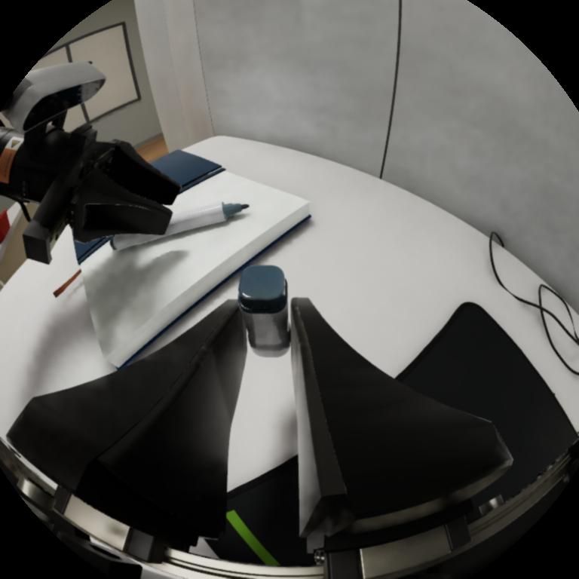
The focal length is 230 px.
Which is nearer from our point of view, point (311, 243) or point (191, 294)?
point (191, 294)

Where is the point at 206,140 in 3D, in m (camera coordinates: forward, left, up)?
(0.410, 0.177, 0.319)

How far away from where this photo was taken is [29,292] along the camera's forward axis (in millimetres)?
183

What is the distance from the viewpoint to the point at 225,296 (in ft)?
0.546

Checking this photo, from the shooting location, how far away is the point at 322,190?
249 millimetres

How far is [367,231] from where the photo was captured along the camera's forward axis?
8.04 inches

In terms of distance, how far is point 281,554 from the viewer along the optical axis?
0.064 meters

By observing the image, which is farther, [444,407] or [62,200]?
[62,200]

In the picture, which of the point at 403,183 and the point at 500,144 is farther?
the point at 403,183

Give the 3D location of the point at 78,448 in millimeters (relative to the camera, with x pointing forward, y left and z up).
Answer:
(13, 21, -16)

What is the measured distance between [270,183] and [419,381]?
0.254 meters

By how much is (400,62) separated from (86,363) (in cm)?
41.6

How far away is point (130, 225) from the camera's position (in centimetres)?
14.3

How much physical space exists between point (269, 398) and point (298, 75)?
381 millimetres

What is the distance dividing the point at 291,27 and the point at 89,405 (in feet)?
1.317

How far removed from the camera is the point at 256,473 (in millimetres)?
97

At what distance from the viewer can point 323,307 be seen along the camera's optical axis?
158 millimetres
